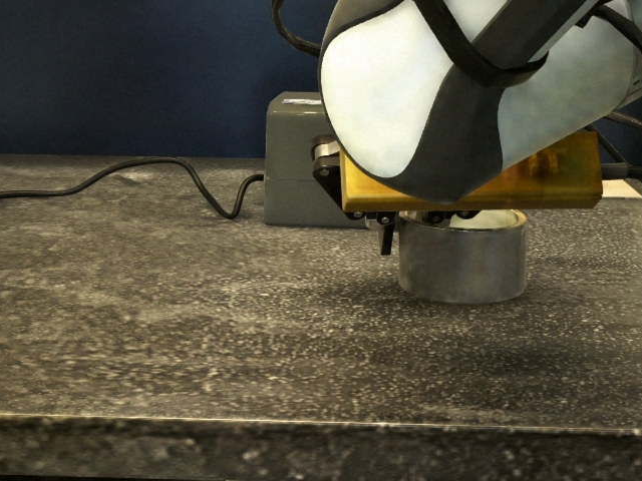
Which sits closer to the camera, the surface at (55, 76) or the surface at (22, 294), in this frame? the surface at (22, 294)
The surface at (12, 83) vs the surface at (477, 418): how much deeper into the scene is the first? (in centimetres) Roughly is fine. 59 cm
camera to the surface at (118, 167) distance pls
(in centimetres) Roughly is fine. 102 cm
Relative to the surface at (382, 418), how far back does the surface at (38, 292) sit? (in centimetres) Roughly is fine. 19 cm
